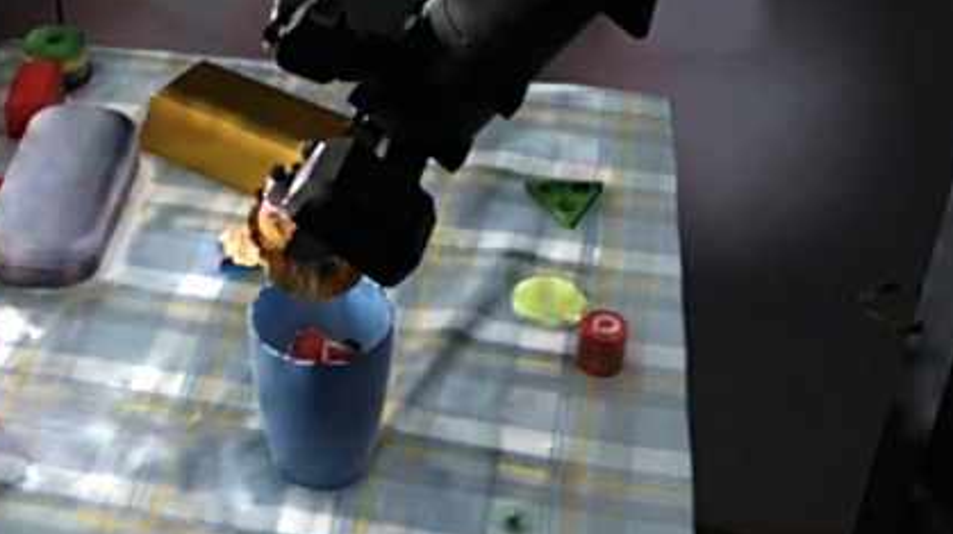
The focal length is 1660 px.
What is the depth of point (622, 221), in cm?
110.3
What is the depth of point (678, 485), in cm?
91.5
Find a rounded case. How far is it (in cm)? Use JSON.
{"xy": [83, 167], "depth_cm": 108.7}
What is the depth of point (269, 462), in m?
0.928
